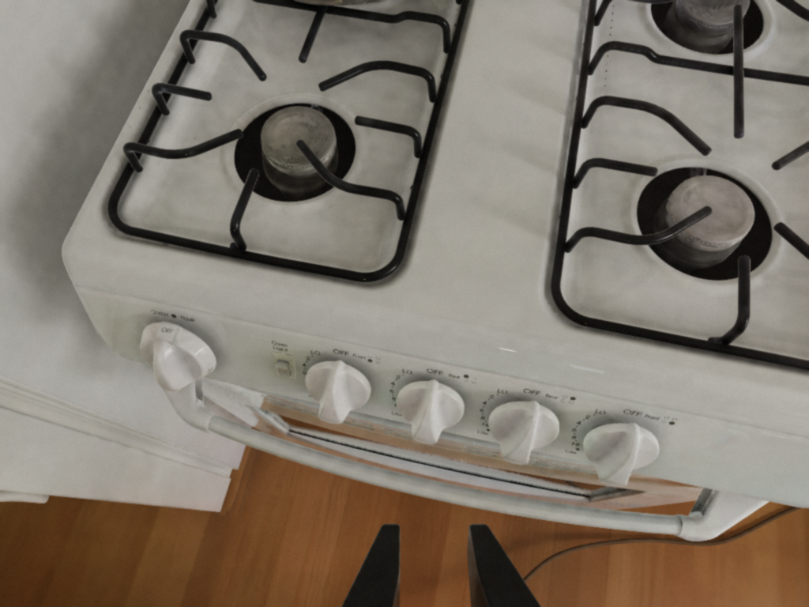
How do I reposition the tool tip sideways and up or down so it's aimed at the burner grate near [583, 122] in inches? 5.3 in right, then 1.6 in up.
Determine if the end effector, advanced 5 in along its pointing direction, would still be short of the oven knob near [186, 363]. Yes.
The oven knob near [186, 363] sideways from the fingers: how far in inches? 6.9 in left.
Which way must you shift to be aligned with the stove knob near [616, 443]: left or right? Right.
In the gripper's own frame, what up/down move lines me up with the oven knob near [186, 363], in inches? 4.9 in down.
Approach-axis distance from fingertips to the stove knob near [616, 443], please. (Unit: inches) Around 8.2 in.
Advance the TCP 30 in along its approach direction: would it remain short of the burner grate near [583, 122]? No.
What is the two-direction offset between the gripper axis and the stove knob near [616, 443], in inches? 5.6 in right, then 6.0 in down.
